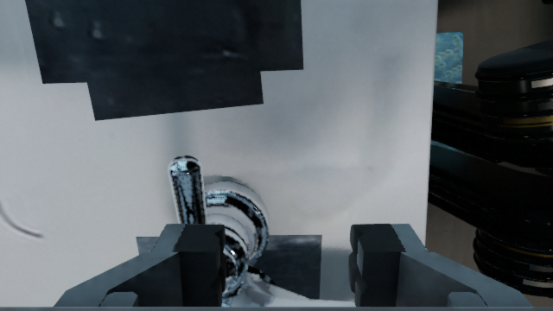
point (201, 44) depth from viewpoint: 24cm
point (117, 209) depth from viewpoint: 28cm
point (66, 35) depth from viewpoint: 24cm
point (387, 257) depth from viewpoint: 10cm
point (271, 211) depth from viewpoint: 27cm
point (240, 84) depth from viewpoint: 25cm
